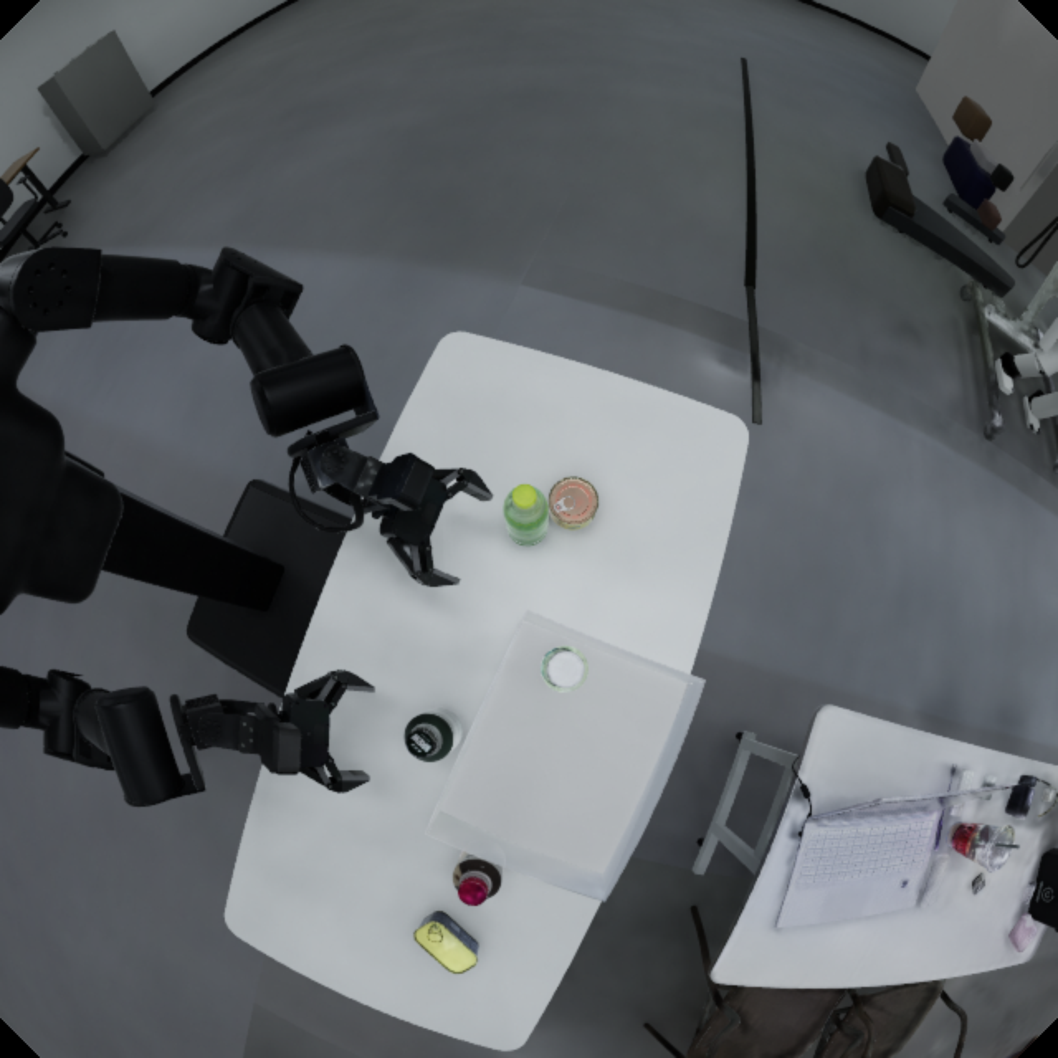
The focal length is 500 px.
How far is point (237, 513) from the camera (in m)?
1.37
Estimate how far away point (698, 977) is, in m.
1.13
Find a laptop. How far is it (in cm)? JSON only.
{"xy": [891, 835], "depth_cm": 66.0}
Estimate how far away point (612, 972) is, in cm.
116.0
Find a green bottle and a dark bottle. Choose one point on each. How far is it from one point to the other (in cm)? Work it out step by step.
Green bottle: at (521, 524), depth ≈ 63.7 cm
Dark bottle: at (450, 726), depth ≈ 59.9 cm
Difference across the image ≈ 27.5 cm
Depth difference = 63.7 − 59.9 = 3.8 cm
Distance = √(difference across the image² + depth difference²) = √(27.5² + 3.8²) = 27.8 cm
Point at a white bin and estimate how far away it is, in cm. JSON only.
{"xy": [523, 799], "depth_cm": 64.4}
